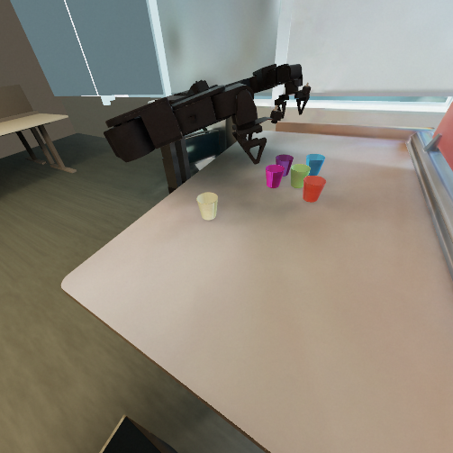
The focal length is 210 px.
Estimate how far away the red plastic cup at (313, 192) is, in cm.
80.1
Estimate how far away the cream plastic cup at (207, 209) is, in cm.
77.0
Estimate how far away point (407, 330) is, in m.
0.428
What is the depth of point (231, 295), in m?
0.523
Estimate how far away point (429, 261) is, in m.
0.551
